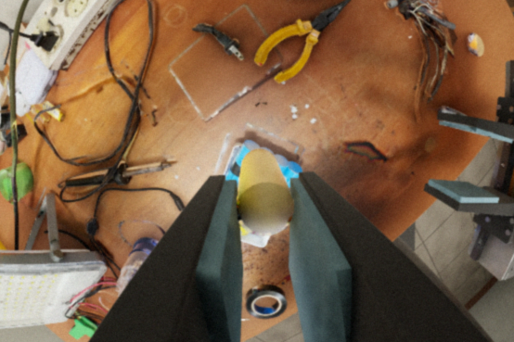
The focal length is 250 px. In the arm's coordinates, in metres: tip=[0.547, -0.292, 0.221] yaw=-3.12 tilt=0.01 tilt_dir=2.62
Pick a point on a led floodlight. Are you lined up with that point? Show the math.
Led floodlight: pixel (6, 273)
Where the gripper would land: (253, 130)
Error right in the image ≈ -0.305 m
Error up in the image ≈ -0.116 m
Image right, in the arm's axes = (cos(yaw), sin(yaw)) = (cos(-3.12), sin(-3.12)) = (-1.000, -0.022)
Image up, in the arm's axes = (-sin(yaw), cos(yaw)) = (0.022, -1.000)
Move = error right × image right + error up × image up = -0.305 × (-1.000, -0.022) + (-0.116) × (0.022, -1.000) = (0.302, 0.123) m
Target = tip + move = (0.547, -0.292) + (0.302, 0.123) = (0.849, -0.169) m
Distance to move = √(0.302² + 0.123²) = 0.326 m
Lined up (within 0.02 m)? 0.326 ≥ 0.02, so no
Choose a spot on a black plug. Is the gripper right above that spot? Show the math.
Black plug: pixel (45, 37)
Where the gripper would land: (253, 130)
Error right in the image ≈ -0.249 m
Error up in the image ≈ 0.150 m
Image right, in the arm's axes = (cos(yaw), sin(yaw)) = (cos(-3.12), sin(-3.12)) = (-1.000, -0.022)
Image up, in the arm's axes = (-sin(yaw), cos(yaw)) = (0.022, -1.000)
Move = error right × image right + error up × image up = -0.249 × (-1.000, -0.022) + 0.150 × (0.022, -1.000) = (0.252, -0.145) m
Target = tip + move = (0.547, -0.292) + (0.252, -0.145) = (0.799, -0.437) m
Distance to move = √(0.252² + (-0.145)²) = 0.291 m
Lined up (within 0.02 m)? 0.291 ≥ 0.02, so no
